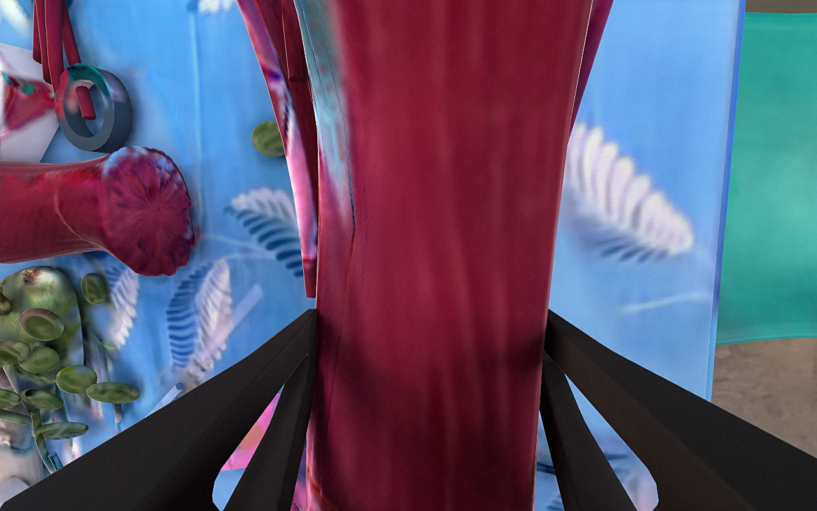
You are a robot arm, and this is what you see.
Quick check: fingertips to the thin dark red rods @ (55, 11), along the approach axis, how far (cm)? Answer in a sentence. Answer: Moving straight along its axis, the tool tip reaches the level of the thin dark red rods @ (55, 11) after 19.4 cm.
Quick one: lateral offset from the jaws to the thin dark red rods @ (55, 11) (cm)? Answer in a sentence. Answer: The horizontal offset in the image from the tool tip to the thin dark red rods @ (55, 11) is 24.4 cm to the left.
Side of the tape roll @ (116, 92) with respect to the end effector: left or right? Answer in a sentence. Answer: For alignment with the tape roll @ (116, 92), the direction of travel is left.
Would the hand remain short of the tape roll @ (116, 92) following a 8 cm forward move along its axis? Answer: yes
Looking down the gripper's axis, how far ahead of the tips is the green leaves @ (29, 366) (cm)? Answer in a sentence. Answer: The remaining forward travel before the fingers are even with the green leaves @ (29, 366) is 8.4 cm.
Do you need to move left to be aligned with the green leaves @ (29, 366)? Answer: yes
